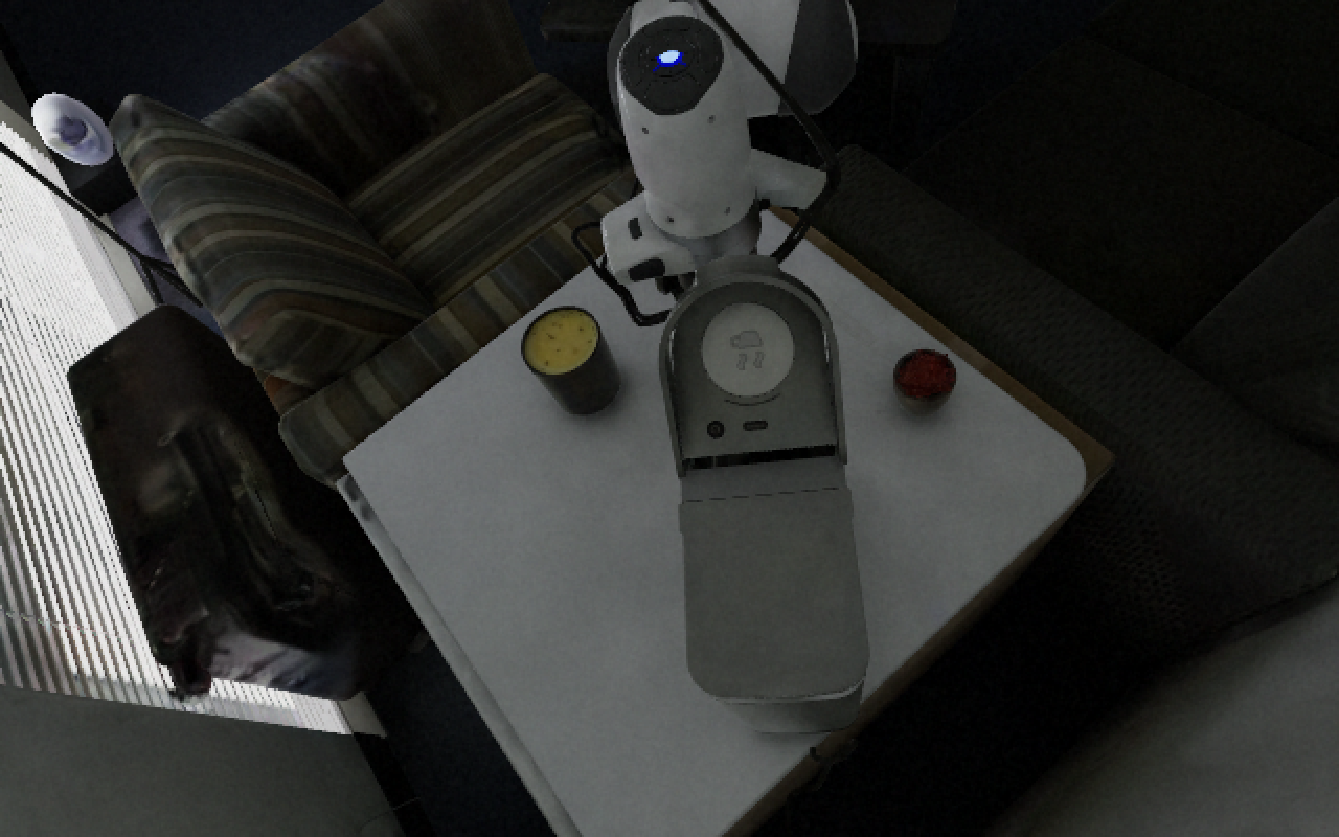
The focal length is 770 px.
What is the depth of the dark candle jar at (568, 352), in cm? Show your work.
True span: about 12.6 cm
Edges: (539, 315), (608, 403)
Apparent span = sqrt((608 - 539)^2 + (403 - 315)^2) = 112 px
Depth = focal length * true span / apparent span = 770 * 12.6 / 112 = 86.6 cm
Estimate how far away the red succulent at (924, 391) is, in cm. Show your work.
True span: about 6.8 cm
Edges: (924, 349), (924, 416)
Apparent span = 416 - 349 = 67 px
Depth = focal length * true span / apparent span = 770 * 6.8 / 67 = 78.1 cm
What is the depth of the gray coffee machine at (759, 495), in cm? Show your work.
True span: about 10.8 cm
Edges: (682, 503), (849, 487)
Apparent span = sqrt((849 - 682)^2 + (503 - 487)^2) = 168 px
Depth = focal length * true span / apparent span = 770 * 10.8 / 168 = 49.5 cm
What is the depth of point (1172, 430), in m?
0.807
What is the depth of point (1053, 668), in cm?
129.6
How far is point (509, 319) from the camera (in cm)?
105.1
